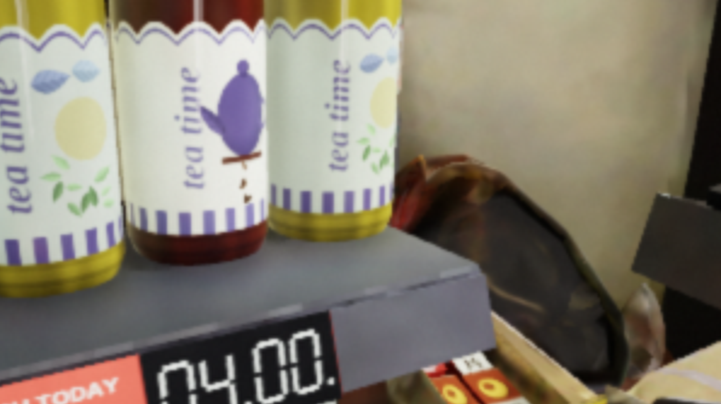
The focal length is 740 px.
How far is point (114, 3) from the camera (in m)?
0.279
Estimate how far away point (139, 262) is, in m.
0.306
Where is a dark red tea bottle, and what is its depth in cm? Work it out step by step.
Pixel: (185, 52)
Edge pixels: (111, 34), (265, 30)
Size in the image = sqrt((265 - 111)^2 + (34 - 30)^2) = 154 px
Actual size: about 5.9 cm
Distance = focal length * actual size / size in the image = 740 * 5.9 / 154 = 28.4 cm
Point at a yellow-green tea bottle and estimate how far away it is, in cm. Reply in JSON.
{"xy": [15, 156], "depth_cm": 25.0}
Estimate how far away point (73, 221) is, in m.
0.265
